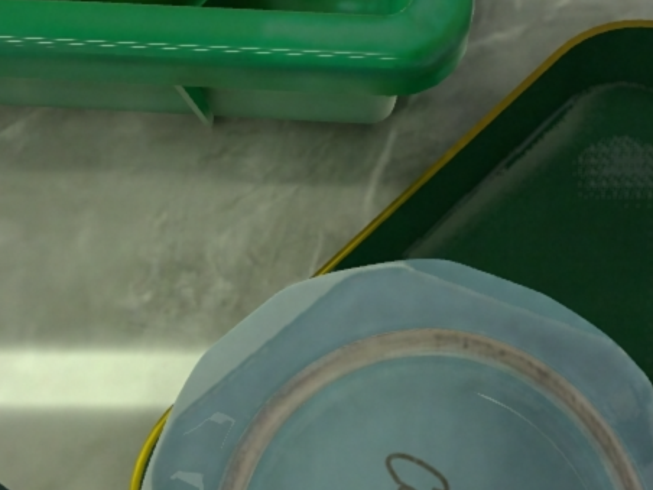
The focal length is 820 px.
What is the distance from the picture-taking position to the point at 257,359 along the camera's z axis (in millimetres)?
95

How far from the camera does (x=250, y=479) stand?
0.291ft

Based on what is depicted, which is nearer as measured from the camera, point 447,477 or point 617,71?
point 447,477

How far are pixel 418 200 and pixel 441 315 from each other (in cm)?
10.4

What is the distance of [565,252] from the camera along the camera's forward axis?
209 mm

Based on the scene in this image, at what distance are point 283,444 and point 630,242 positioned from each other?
146 mm

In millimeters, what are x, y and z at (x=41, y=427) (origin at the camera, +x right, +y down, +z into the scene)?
(-71, 45, 206)

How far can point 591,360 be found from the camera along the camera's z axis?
9.2 cm

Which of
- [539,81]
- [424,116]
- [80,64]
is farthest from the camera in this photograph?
[424,116]

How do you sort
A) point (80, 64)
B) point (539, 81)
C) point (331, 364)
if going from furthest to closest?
point (539, 81) > point (80, 64) > point (331, 364)

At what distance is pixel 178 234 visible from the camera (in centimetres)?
21.8

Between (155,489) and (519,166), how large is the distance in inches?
5.84

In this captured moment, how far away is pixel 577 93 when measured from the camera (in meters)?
0.217

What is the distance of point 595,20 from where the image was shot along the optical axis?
23.0cm

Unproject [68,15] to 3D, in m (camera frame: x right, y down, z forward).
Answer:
(-0.051, -0.046, 0.165)

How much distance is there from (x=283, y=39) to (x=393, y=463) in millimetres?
97

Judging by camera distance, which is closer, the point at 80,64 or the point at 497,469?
the point at 497,469

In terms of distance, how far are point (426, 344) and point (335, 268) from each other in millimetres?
99

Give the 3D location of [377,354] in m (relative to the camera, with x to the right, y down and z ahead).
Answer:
(0.006, 0.012, 0.091)

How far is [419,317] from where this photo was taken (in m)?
0.094

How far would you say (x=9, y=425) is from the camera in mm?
207

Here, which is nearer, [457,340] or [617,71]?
[457,340]

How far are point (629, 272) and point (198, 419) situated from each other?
5.78 inches
